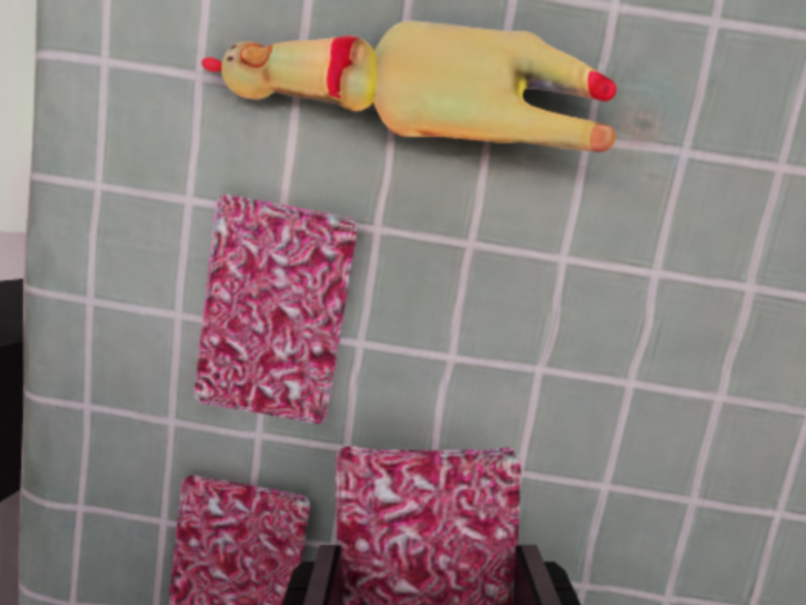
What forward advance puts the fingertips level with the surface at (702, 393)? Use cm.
7.9 cm
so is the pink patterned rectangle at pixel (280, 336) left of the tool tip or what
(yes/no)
Yes
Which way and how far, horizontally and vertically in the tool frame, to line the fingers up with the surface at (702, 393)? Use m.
0.118 m to the right and 0.038 m up
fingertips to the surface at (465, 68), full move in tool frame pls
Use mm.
13 mm to the right, 159 mm up and 54 mm forward
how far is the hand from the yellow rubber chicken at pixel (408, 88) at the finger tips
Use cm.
16.4 cm
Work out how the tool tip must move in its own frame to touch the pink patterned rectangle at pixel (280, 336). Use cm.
5.9 cm to the left, 6.2 cm up and 8.0 cm forward
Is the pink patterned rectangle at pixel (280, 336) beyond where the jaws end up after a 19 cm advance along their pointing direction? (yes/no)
No
